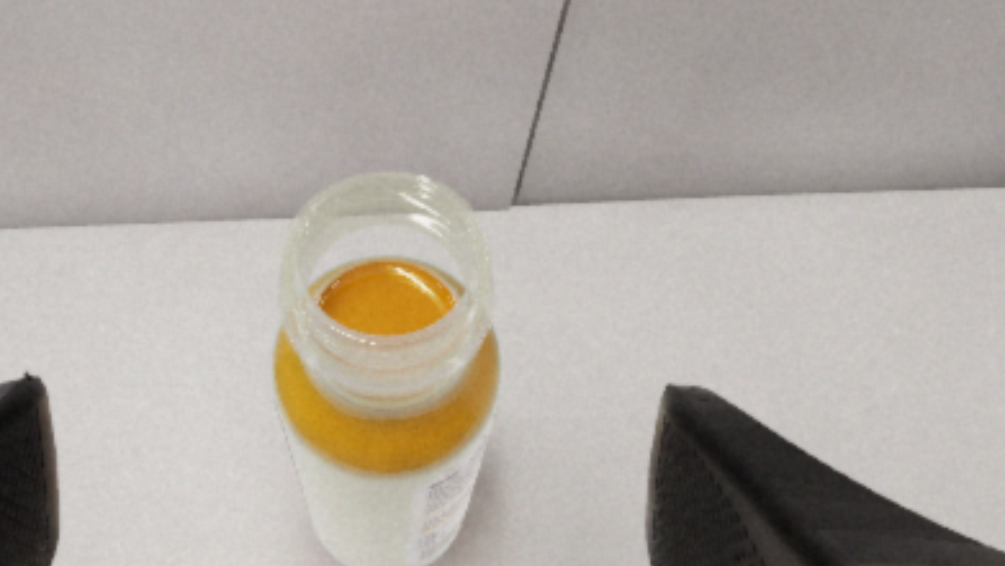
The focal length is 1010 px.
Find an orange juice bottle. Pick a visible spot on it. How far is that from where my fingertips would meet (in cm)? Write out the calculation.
Where the fingertips would meet: at (352, 447), depth: about 12.7 cm
Orange juice bottle: at (399, 446), depth: about 21.2 cm
Ahead = object depth - fingertip depth = 21.2 - 12.7 = 8.5 cm
Right of the fingertips: about 0.7 cm
Down from the fingertips: about 1.7 cm
Distance = sqrt(ahead^2 + right^2 + down^2) = sqrt(8.5^2 + 0.7^2 + 1.7^2) = 8.7 cm
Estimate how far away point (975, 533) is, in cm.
34.0
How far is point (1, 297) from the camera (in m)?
0.38
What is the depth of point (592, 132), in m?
0.35
